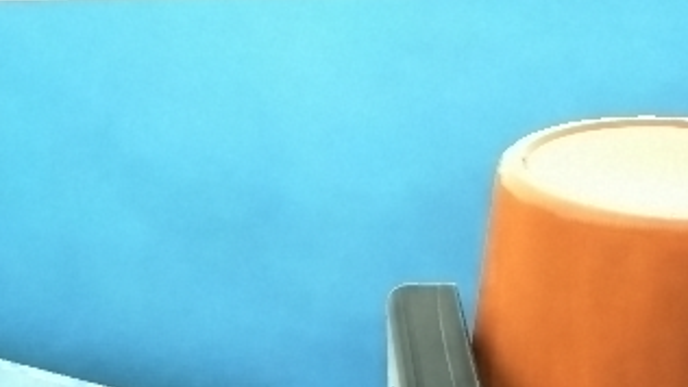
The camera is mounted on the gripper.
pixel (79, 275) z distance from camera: 29 cm.
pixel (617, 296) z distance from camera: 14 cm.
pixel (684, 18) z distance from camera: 23 cm.
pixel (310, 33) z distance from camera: 26 cm.
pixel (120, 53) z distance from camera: 28 cm.
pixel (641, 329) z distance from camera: 14 cm.
